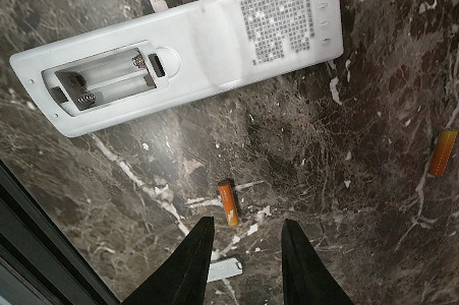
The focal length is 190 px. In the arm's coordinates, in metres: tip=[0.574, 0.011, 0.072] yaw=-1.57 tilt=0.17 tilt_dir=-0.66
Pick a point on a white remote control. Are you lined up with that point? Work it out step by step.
White remote control: pixel (170, 53)
Going straight down, the gripper lands at: (241, 171)
Error right in the picture ≈ -0.042 m
Error up in the picture ≈ 0.084 m
Picture right, in the arm's axes = (cos(yaw), sin(yaw)) = (cos(-1.57), sin(-1.57)) = (0.001, -1.000)
Picture up, in the arm's axes = (-sin(yaw), cos(yaw)) = (1.000, 0.001)
Move = error right × picture right + error up × picture up = -0.042 × (0.001, -1.000) + 0.084 × (1.000, 0.001) = (0.084, 0.042) m
Goal = tip + move = (0.574, 0.011) + (0.084, 0.042) = (0.658, 0.053) m
Distance to move = √(0.084² + 0.042²) = 0.094 m
Lined up (within 0.02 m)? 0.094 ≥ 0.02, so no
